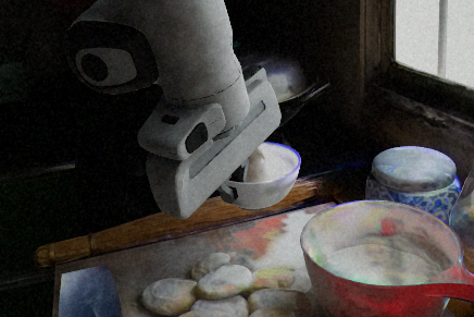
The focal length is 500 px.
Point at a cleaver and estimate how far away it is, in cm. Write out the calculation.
Position in the image: (95, 287)
Edge pixels: (58, 314), (121, 314)
Size in pixels = 121 - 58 = 63 px
Physical size: about 8.1 cm
Distance from the camera = focal length * physical size / size in pixels = 500 * 8.1 / 63 = 64.3 cm
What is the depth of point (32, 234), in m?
1.358
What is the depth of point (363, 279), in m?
0.568
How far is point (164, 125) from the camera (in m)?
0.517
